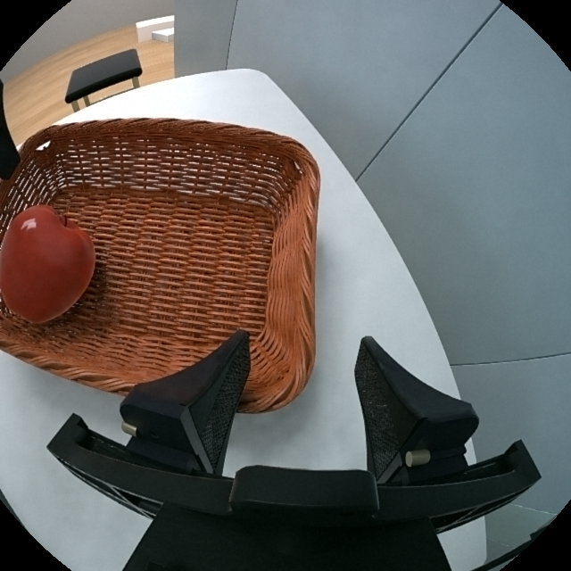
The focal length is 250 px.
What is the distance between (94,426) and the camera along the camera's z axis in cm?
13.5

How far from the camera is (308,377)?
131mm

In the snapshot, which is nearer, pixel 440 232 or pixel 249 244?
pixel 249 244

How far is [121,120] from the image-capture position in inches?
5.36

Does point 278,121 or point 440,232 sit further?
point 440,232

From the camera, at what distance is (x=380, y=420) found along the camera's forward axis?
76 millimetres

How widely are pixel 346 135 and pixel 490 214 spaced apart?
25.0cm

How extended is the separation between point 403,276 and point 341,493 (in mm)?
255

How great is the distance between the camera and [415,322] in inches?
9.21

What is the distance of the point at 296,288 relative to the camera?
0.493 feet

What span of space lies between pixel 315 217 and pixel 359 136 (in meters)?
0.269

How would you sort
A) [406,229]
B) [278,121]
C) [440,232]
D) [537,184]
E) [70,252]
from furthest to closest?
[406,229], [440,232], [278,121], [537,184], [70,252]

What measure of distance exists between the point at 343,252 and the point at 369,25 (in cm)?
31.1

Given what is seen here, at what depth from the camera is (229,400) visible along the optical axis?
0.300ft

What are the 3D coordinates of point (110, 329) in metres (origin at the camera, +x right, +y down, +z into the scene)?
(-0.133, 0.034, 0.152)

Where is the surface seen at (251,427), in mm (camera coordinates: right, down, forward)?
(-27, 112, 170)

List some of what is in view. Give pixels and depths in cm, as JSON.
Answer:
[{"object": "stool", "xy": [111, 74], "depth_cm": 58.9}, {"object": "basket", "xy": [293, 241], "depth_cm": 17.9}, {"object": "apple", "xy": [33, 277], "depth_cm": 9.0}]

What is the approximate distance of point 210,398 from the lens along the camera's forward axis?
69 millimetres
